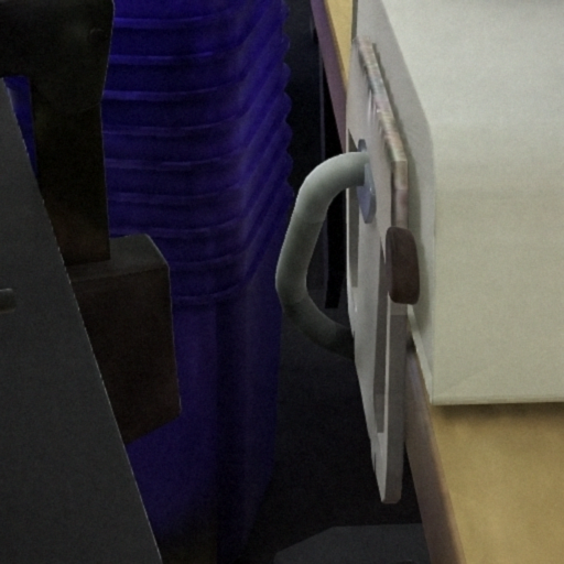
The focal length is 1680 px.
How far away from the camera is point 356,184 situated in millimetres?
432

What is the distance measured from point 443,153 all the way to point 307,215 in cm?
10.0

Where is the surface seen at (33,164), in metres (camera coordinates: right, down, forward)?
(-0.203, -0.096, 1.374)

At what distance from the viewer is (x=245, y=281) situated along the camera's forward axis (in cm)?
141.8

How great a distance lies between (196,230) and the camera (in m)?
1.367

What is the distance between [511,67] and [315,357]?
1544 mm

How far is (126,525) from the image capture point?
0.278m

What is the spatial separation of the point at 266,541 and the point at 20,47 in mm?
1234

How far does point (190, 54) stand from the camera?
1.306m

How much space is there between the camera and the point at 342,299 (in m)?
2.049

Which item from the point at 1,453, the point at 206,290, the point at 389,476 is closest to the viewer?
the point at 1,453

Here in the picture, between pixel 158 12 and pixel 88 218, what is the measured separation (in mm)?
880

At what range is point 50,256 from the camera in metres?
0.371

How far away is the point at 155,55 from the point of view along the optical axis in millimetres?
1307

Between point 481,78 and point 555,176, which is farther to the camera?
point 481,78

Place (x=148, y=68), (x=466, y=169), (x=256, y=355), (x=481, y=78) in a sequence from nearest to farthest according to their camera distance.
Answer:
(x=466, y=169) → (x=481, y=78) → (x=148, y=68) → (x=256, y=355)

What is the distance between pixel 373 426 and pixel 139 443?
3.497 ft

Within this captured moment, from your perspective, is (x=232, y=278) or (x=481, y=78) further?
(x=232, y=278)

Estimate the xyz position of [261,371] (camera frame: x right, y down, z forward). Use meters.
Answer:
(-0.019, 0.083, 1.553)

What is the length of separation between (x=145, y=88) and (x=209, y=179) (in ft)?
0.299

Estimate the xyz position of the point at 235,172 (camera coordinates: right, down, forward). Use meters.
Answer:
(-0.038, -0.089, 1.373)

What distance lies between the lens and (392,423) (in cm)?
39.4

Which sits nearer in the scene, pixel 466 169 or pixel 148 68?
pixel 466 169
